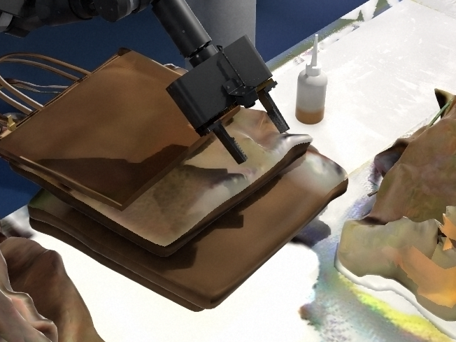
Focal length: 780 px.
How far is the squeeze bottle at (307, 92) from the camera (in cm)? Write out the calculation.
True size ≈ 5.6 cm
Edges: (296, 91), (326, 94)
Apparent size = √((326 − 296)² + (94 − 91)²) = 30 px
Depth = focal length × true size / apparent size = 780 × 5.6 / 30 = 145.6 cm
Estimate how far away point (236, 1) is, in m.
1.794
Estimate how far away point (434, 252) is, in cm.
116.2
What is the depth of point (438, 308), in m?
1.152
